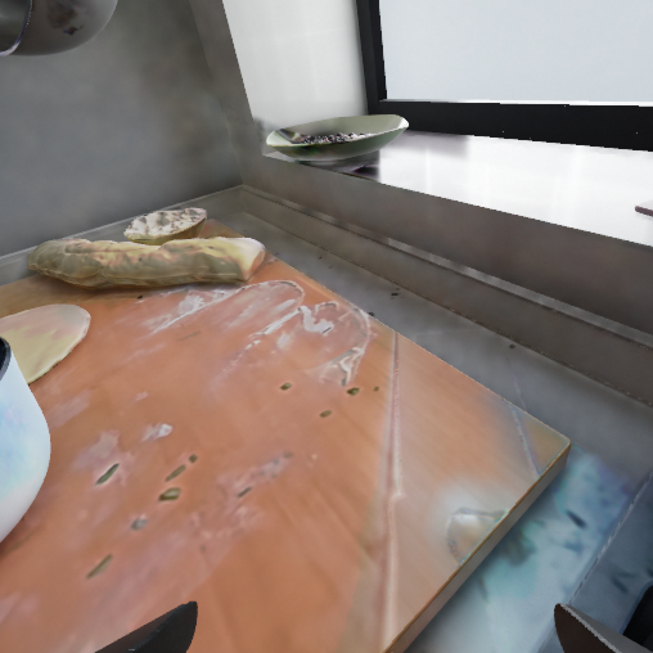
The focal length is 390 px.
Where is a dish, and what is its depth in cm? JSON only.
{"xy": [381, 124], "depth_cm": 63.1}
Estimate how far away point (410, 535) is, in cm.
20.6
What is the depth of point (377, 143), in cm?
52.4
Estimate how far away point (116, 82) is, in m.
0.57
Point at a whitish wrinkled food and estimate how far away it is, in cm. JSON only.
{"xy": [183, 219], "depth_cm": 56.8}
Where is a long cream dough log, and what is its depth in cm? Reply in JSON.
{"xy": [221, 257], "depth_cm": 45.6}
